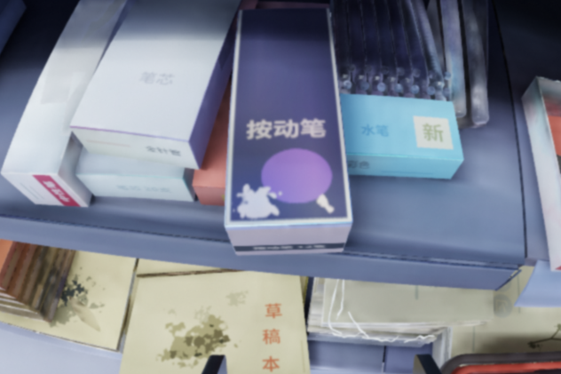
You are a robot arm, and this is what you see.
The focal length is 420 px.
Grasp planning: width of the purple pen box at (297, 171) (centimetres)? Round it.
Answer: 5 centimetres
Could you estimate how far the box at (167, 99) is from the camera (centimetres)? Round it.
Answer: 20 centimetres
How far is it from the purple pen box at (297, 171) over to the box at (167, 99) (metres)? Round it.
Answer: 0.08 metres
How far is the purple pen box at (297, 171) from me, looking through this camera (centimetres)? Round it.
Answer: 18 centimetres
